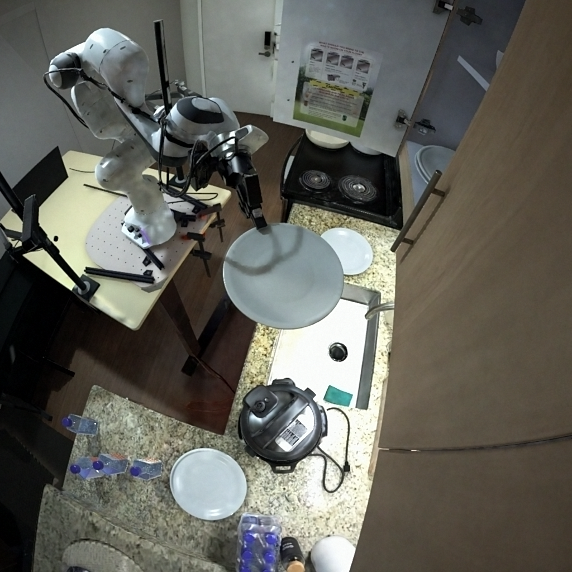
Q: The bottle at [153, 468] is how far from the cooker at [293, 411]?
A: about 51.5 centimetres
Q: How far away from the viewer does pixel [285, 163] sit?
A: about 161.5 centimetres
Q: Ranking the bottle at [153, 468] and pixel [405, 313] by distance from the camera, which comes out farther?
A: the bottle at [153, 468]
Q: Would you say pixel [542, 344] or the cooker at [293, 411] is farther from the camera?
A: the cooker at [293, 411]
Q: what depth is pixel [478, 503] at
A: about 15.6 centimetres
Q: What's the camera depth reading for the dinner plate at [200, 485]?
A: about 79.9 centimetres
